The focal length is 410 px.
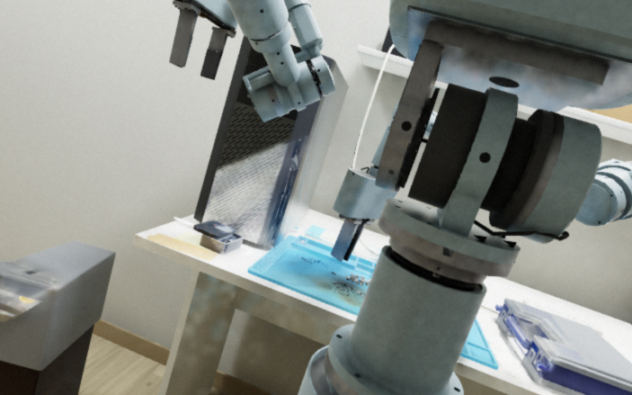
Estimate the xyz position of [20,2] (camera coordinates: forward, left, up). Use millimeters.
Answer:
(1544, 1110, 732)

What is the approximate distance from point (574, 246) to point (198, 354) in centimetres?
119.2

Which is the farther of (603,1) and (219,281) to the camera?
(219,281)

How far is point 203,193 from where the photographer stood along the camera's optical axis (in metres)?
0.886

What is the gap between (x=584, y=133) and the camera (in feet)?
1.040

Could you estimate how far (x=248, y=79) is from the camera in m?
0.716

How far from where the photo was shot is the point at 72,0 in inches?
59.11

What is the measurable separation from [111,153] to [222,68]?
53.8 centimetres

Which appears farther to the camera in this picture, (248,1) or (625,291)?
(625,291)

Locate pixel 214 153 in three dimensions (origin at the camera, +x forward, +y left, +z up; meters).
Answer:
(0.871, 0.215, 0.093)

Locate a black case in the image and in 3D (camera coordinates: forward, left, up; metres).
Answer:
(212,240), at (0.783, 0.196, -0.082)

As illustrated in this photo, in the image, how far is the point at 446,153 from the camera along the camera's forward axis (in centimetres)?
32.7

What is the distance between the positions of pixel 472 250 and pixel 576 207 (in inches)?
3.19

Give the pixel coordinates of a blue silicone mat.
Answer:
(309, 282)

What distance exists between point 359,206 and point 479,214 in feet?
2.298

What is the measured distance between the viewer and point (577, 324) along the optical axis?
864mm

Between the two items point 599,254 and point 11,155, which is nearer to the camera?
point 599,254

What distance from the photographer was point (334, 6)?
1325 millimetres

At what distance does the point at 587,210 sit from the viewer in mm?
549
